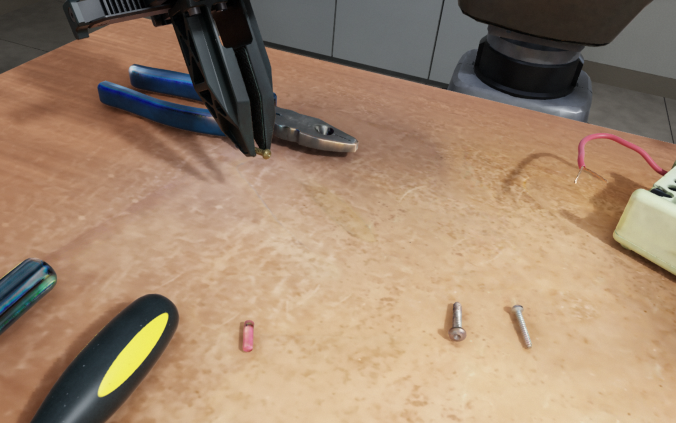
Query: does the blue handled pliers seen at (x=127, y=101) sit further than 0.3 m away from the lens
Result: yes
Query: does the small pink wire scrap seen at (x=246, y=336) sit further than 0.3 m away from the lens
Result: no
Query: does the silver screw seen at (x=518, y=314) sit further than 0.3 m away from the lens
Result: no
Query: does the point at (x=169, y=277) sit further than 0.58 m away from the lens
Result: no
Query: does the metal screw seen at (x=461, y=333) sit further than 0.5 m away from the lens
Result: no
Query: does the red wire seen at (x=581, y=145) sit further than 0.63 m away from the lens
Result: no
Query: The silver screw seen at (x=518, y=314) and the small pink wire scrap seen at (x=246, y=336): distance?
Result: 0.125 m
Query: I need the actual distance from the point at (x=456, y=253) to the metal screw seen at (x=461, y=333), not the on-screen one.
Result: 0.061 m
